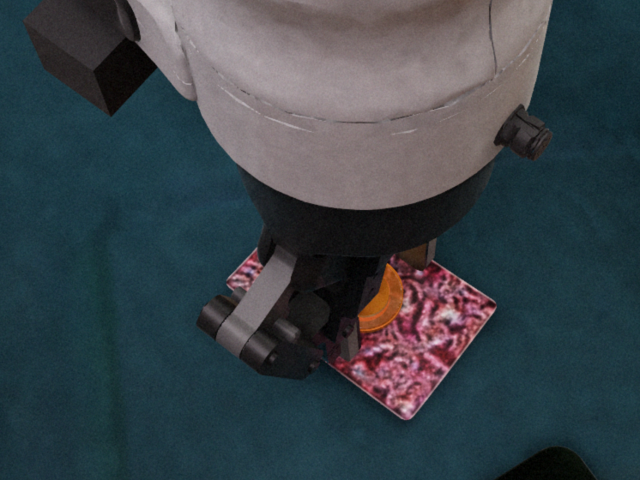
The picture puts the point at (224, 255) at a depth of 52 cm.
The picture puts the point at (229, 475) at a depth of 49 cm.
The picture puts the point at (407, 324) at a depth of 51 cm.
The picture puts the point at (178, 283) at a depth of 52 cm.
The picture puts the point at (350, 167) at a depth of 31 cm.
The picture puts the point at (590, 172) at a depth of 53 cm.
The point at (310, 4) appears at a camera distance of 25 cm.
The distance separating the point at (350, 167) and the point at (310, 4) is roughly 7 cm.
